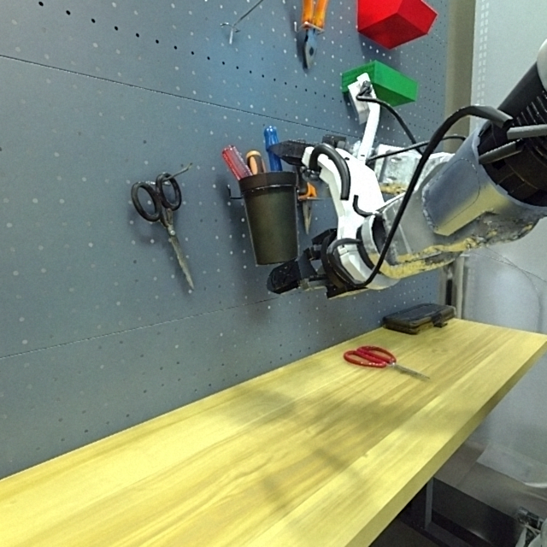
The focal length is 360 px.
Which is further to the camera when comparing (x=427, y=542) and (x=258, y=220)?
(x=427, y=542)

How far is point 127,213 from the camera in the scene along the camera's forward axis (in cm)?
44.5

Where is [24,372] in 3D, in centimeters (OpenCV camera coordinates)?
(-27.0, 10.7, 38.7)

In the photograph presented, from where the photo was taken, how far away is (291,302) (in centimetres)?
65.4

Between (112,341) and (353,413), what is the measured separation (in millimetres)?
333

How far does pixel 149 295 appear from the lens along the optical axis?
47.2 centimetres

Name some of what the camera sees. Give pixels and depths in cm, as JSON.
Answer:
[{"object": "blue screwdriver", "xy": [267, 132], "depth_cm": 49.3}, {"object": "red handled scissors", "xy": [374, 361], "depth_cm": 64.8}, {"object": "black handled scissors", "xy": [162, 200], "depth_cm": 44.5}, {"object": "black tool cup", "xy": [278, 234], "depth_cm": 47.8}, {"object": "orange handled pliers", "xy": [322, 3], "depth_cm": 57.5}, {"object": "red screwdriver", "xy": [230, 153], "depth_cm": 48.4}]

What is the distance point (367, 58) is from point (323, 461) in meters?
0.755

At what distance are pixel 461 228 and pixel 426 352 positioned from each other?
1.862ft

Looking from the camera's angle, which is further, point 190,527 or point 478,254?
point 478,254

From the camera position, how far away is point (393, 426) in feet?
1.508

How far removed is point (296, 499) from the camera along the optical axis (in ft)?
1.125

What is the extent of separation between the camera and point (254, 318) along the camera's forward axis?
597 mm

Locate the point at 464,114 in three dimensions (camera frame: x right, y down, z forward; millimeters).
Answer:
(88, -73, 164)

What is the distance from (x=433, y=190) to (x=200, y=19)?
45.0 centimetres

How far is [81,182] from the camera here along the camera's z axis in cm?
40.7

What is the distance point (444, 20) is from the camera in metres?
0.951

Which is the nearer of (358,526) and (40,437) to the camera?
(358,526)
